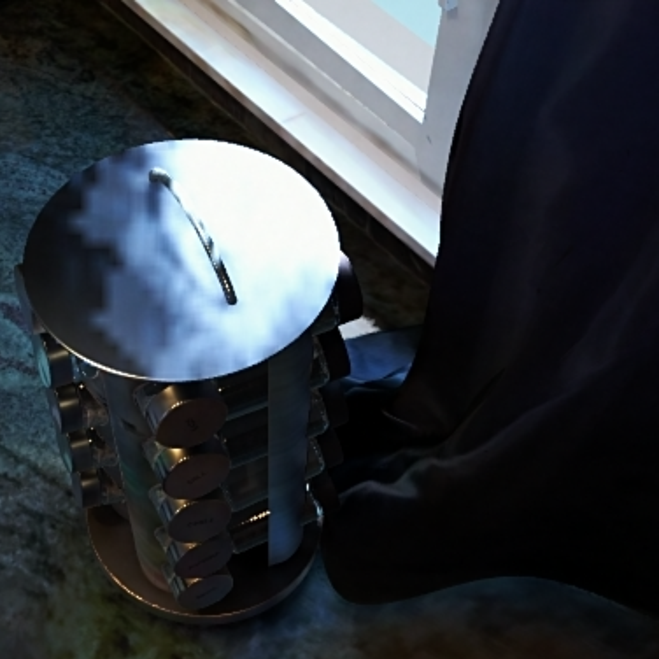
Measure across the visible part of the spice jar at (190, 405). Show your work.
Real size ~ 4.4 cm
Edges: (149, 426), (218, 391)
Size in pixels = sqrt((218 - 149)**2 + (426 - 391)**2) = 77 px
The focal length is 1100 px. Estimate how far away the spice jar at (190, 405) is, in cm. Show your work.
Distance from the camera = focal length * real size / size in pixels = 1100 * 4.4 / 77 = 62.9 cm
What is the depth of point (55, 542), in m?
0.910
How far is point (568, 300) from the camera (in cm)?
66.3
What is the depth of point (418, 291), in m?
1.057
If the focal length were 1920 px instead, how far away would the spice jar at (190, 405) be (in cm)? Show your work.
Distance from the camera = focal length * real size / size in pixels = 1920 * 4.4 / 77 = 109.7 cm
